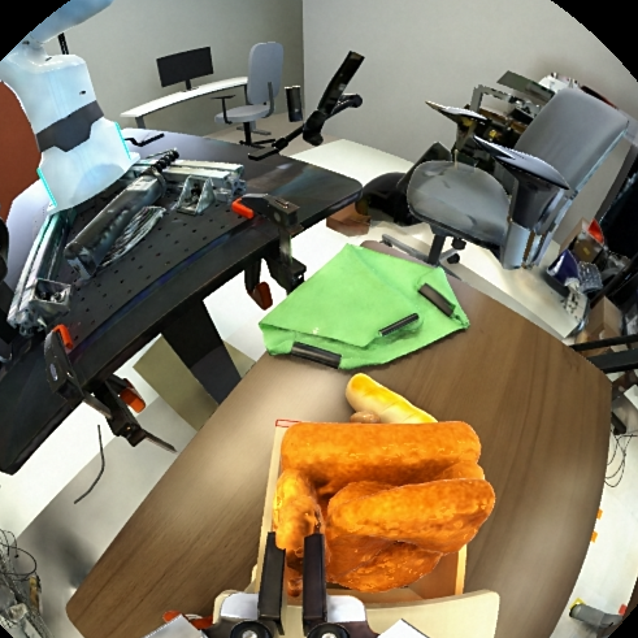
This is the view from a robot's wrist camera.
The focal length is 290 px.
### Relative to the camera, is the point at (473, 389) farther off than the grey office chair at (461, 187)? Reply YES or NO.
NO

### What's the range from the camera to the chunky orange toy at (425, 513) in m?
around 0.084 m

### Is the green cloth at (365, 290) farther from the camera than the point at (508, 186), or is it the other way around?
the point at (508, 186)

